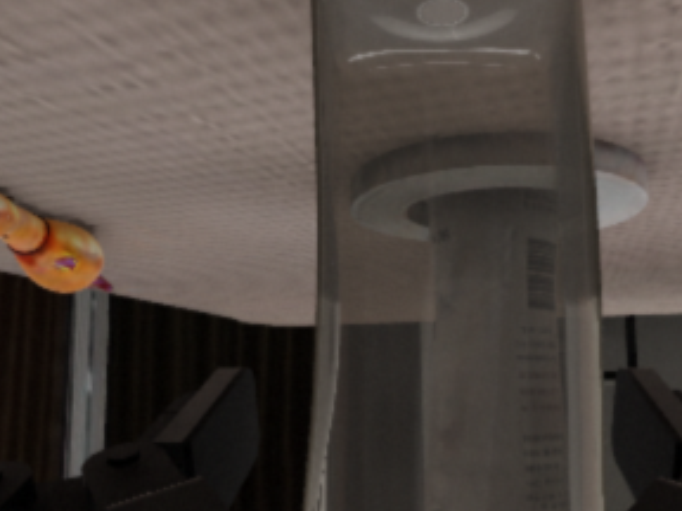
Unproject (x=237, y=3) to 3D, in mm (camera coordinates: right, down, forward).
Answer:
(-24, -60, 167)

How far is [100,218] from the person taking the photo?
374 mm

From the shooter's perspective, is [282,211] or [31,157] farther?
[282,211]

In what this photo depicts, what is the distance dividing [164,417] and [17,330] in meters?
0.85

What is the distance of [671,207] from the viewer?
0.32m

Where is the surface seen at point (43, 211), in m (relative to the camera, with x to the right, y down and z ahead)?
(-0.151, -0.021, 0.363)

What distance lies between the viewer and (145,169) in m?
0.29

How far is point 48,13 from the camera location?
0.18 m

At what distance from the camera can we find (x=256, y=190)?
31.5cm

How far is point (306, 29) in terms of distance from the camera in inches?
6.94

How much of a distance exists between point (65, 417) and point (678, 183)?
0.90 meters

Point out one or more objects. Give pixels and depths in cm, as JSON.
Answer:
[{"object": "orange rubber chicken toy", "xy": [53, 256], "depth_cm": 36.3}, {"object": "translucent bottle", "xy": [458, 322], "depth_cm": 11.0}]

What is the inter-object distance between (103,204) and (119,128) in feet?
0.35

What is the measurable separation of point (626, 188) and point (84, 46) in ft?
0.64

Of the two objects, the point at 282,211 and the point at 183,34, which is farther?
the point at 282,211

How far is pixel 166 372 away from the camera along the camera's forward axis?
1040mm

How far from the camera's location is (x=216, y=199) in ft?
1.09
